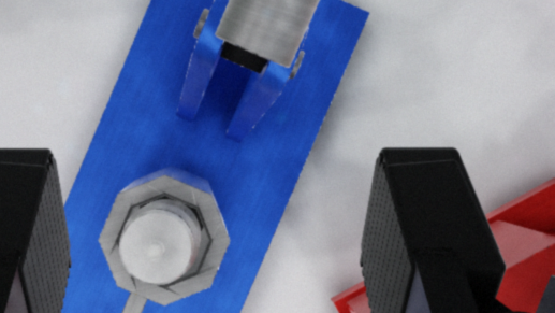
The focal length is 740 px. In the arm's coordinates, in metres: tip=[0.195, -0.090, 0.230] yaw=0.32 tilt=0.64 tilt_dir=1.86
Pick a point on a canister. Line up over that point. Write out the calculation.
Canister: at (157, 243)
Going straight down, the gripper lands at: (201, 157)
Offset right in the image ≈ -0.012 m
Offset up in the image ≈ -0.019 m
Image right, in the arm's axes = (cos(yaw), sin(yaw)) = (cos(0.32), sin(0.32)) = (0.949, 0.315)
Image up, in the arm's axes = (-sin(yaw), cos(yaw)) = (-0.315, 0.949)
Move = offset right × image right + offset up × image up = -0.012 × (0.949, 0.315) + (-0.019) × (-0.315, 0.949) = (-0.005, -0.022) m
Goal = tip + move = (0.195, -0.090) + (-0.005, -0.022) = (0.190, -0.112) m
Distance to move = √((-0.005)² + (-0.022)²) = 0.023 m
Lined up before the move (within 0.02 m)? 0.023 ≥ 0.02, so no
